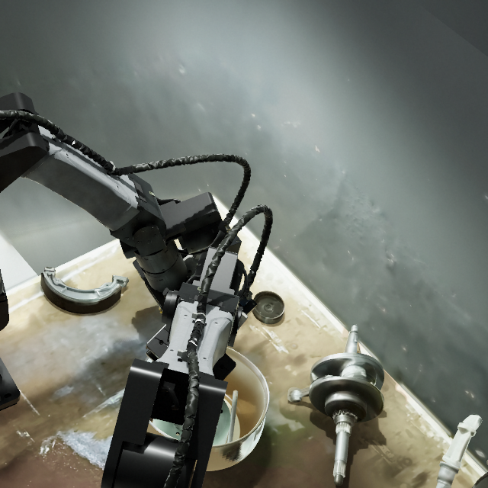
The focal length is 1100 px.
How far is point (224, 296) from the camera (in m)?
1.230
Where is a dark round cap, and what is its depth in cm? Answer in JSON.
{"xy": [274, 313], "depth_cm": 168.2}
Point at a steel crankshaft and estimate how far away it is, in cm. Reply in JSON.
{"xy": [355, 383], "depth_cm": 150.0}
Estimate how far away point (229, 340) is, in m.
1.217
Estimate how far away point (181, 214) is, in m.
1.450
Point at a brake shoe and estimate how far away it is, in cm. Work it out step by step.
Location: (97, 301)
Edge pixels: (42, 287), (120, 297)
Apparent size = √((120 − 42)² + (297 − 287)²) = 79 px
Real size ≈ 11.6 cm
Distance = focal length × real size ÷ apparent size = 1100 × 11.6 ÷ 79 = 161.5 cm
